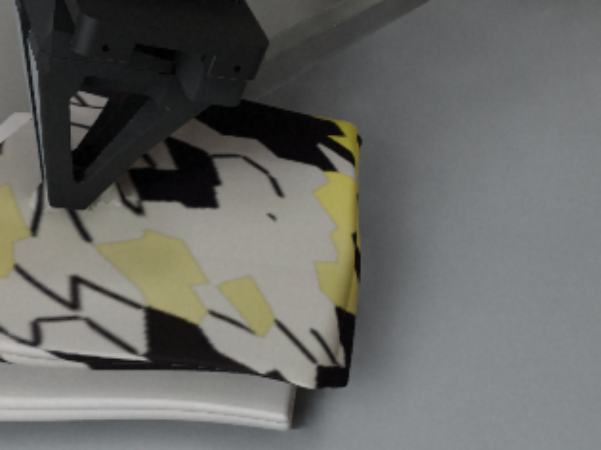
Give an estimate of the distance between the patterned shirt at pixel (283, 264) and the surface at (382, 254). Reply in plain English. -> Just about 92 mm.
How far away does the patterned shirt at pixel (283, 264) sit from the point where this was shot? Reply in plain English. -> Looks like 517 mm.
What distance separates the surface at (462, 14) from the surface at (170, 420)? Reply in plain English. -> Around 382 mm.
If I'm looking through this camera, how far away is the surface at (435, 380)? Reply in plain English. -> Looks like 533 mm.
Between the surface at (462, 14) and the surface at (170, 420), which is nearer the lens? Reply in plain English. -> Pretty sure it's the surface at (170, 420).
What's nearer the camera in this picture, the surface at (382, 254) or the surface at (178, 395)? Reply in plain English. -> The surface at (178, 395) sits closer.
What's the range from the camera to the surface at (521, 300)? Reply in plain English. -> It's about 580 mm away.
